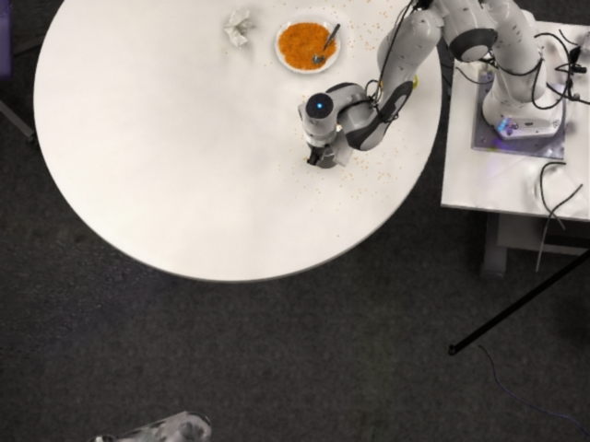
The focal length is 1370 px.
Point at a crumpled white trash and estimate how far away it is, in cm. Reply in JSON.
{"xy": [236, 30], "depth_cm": 405.2}
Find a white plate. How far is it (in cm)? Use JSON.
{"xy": [292, 21], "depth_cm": 406.4}
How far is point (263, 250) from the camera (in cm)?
384.7
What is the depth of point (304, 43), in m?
4.040
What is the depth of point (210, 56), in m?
4.053
